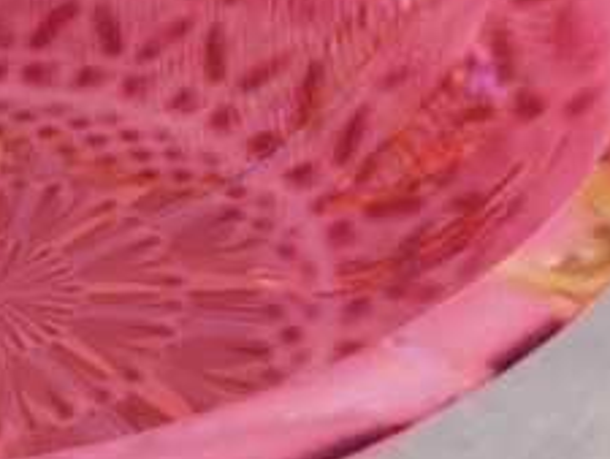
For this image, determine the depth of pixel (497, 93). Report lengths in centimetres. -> 31.6 cm.
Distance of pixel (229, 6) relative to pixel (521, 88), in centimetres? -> 9.5 cm.
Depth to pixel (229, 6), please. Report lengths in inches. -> 14.7 in.
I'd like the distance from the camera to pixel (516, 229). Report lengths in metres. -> 0.286 m.
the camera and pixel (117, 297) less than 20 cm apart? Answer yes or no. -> No.
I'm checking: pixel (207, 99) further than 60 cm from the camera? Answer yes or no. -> No.
